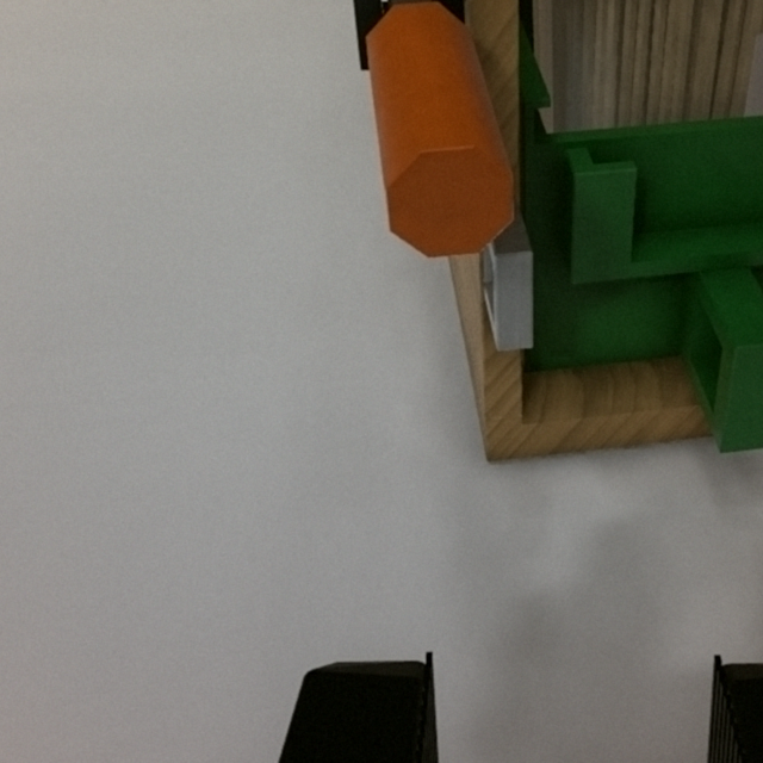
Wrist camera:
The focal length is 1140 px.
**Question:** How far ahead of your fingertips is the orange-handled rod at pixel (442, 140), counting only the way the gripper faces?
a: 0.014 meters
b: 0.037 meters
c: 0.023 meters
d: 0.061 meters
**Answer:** b

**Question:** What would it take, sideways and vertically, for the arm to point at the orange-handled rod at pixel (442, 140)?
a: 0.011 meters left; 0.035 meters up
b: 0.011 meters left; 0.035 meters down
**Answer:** a

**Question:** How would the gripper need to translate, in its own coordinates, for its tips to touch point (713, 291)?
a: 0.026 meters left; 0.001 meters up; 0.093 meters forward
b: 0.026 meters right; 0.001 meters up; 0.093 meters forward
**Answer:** b

